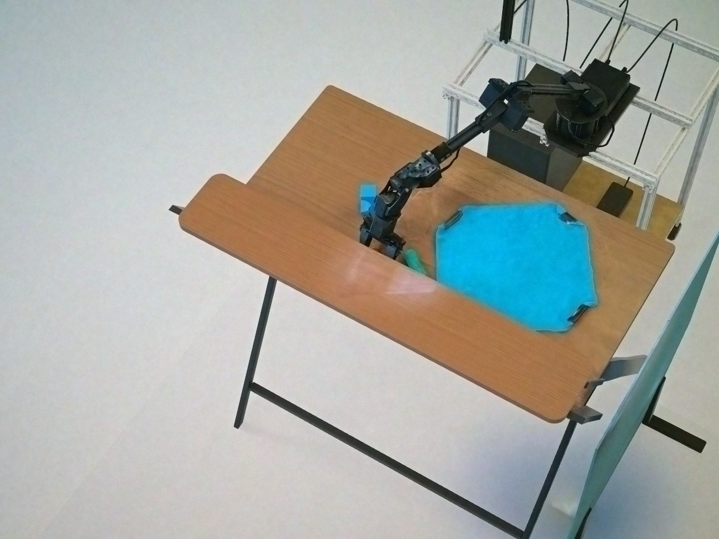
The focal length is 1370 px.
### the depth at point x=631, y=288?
2.66 m

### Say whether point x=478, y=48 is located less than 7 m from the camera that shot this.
yes

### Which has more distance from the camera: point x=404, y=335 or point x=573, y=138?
point x=573, y=138

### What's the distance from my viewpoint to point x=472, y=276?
2.68 m

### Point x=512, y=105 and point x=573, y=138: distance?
0.31 m

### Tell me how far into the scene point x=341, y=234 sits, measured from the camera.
2.58 m

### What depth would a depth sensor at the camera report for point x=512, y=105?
2.60 m

